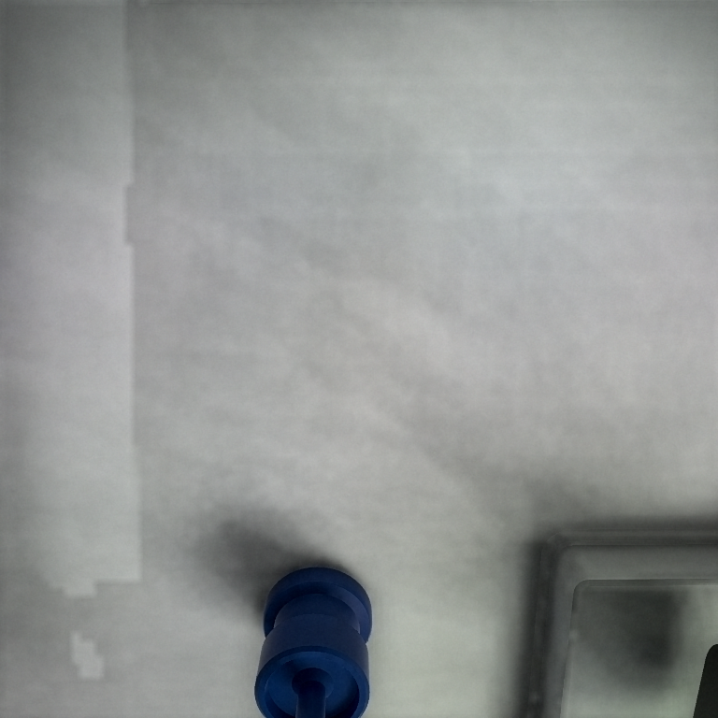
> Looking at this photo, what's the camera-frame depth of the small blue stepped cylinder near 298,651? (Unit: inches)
Estimated at 3 inches.
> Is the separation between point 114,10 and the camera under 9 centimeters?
Yes.
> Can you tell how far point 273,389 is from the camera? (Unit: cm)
Somewhere near 8 centimeters.
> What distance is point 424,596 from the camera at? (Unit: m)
The depth is 0.09 meters.
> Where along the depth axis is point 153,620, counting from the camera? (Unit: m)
Roughly 0.09 meters from the viewpoint.
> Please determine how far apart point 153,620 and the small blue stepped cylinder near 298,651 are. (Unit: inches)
Straight line: 1 inch.
